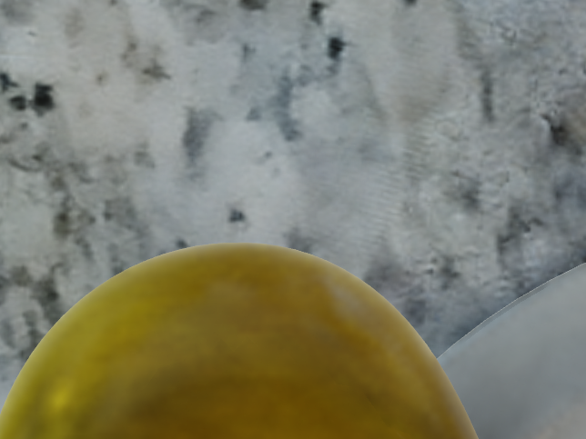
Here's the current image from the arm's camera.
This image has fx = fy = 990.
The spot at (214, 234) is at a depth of 25.3 cm.
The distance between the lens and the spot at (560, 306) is 23.7 cm.
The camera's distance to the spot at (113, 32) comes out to 25.1 cm.
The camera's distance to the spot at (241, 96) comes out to 25.3 cm.
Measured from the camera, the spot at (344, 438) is 9.2 cm away.
